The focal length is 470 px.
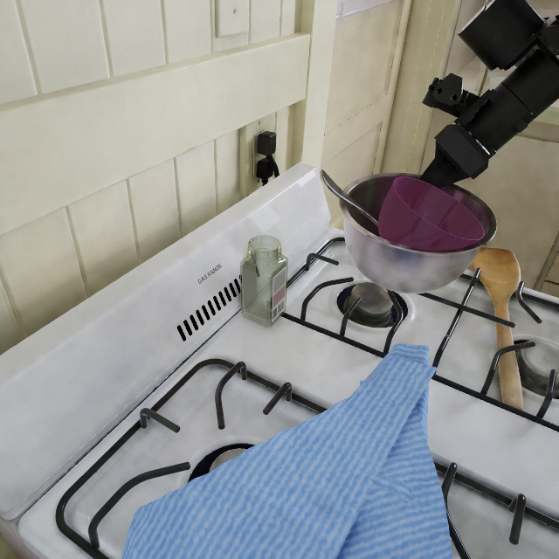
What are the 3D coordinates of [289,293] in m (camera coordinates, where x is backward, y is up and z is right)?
(-0.681, -0.020, 0.014)

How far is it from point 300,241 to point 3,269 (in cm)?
41.1

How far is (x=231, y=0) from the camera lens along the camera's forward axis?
0.586 metres

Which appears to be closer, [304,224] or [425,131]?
[304,224]

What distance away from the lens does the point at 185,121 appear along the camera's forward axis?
56.5 centimetres

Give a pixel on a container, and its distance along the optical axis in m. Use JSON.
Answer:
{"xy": [270, 295], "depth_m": 0.566}

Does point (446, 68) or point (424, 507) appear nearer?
point (424, 507)

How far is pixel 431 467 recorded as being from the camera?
0.347 meters

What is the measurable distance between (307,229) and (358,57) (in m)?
0.780

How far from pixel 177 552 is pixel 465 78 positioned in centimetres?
190.4

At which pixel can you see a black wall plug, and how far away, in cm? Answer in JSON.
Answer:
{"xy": [269, 138], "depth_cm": 72.6}

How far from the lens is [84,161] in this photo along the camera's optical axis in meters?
0.458

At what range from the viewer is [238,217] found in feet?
2.046

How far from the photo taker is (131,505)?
17.12 inches

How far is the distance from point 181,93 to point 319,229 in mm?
320

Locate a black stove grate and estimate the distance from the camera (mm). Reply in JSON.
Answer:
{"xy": [82, 543], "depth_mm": 382}

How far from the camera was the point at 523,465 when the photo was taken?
1.487ft

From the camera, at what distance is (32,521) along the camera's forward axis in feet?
1.299

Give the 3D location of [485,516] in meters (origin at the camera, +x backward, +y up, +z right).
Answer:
(-0.435, -0.218, 0.189)

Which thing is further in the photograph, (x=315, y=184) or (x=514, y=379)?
(x=315, y=184)
